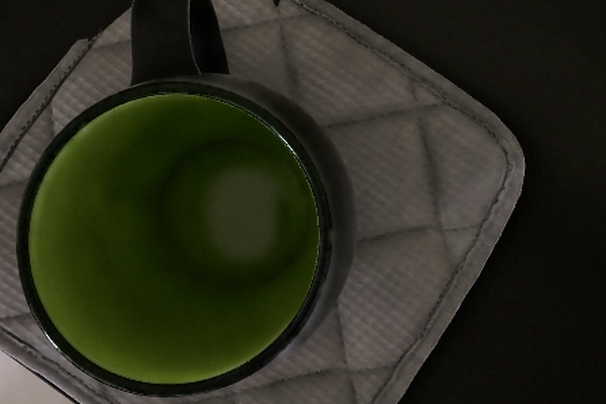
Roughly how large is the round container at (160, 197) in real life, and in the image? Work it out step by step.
Real size: about 9.4 cm
Edge pixels: (99, 382), (269, 88)
Size in the image = sqrt((269 - 99)^2 + (382 - 88)^2) = 340 px
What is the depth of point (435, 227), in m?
0.30
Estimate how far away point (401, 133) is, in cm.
30.2
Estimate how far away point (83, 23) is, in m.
0.31
